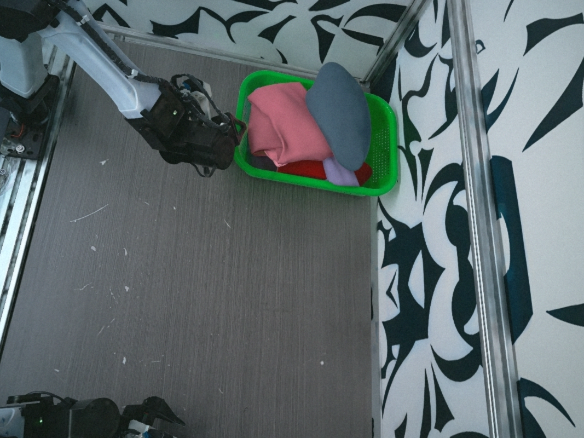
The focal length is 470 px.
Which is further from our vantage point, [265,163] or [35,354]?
[265,163]

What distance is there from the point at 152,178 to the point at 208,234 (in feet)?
0.573

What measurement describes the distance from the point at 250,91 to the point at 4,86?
1.575 feet

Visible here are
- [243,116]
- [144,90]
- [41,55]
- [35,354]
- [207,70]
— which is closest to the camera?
[144,90]

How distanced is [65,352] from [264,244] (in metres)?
0.434

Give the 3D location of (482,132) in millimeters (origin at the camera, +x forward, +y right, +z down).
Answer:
(755, 310, -141)

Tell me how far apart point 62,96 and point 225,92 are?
0.357 meters

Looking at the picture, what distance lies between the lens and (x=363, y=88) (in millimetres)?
1245

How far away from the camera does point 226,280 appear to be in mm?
994

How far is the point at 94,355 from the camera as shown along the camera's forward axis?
2.926 ft

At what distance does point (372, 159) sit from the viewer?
1.160m

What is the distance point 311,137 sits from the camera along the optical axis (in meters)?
0.981

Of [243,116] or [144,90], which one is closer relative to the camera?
[144,90]

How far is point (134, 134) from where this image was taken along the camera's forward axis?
1059mm

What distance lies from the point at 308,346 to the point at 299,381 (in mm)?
73

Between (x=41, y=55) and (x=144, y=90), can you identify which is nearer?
(x=144, y=90)

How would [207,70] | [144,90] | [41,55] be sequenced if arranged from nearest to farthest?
[144,90] → [41,55] → [207,70]

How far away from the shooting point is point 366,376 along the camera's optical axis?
994 millimetres

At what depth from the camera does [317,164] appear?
1.010 m

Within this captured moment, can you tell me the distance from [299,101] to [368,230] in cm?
33.9

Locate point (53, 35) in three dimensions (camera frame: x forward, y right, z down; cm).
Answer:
(64.9, -32.1, -24.8)

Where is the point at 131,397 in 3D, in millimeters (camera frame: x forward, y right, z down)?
(882, -296, 329)

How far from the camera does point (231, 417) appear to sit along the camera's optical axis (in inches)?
35.73
